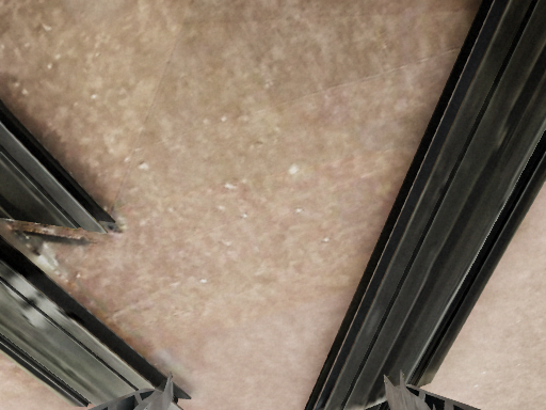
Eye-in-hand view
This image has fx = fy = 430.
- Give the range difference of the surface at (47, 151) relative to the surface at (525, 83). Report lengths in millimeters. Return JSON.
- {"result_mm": 33}
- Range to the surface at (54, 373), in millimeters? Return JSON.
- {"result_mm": 220}
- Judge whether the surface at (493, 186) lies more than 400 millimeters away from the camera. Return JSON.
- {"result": false}
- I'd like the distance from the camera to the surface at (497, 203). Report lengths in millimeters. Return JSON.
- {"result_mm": 170}
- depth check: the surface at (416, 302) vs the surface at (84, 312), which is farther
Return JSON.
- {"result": "surface at (84, 312)"}
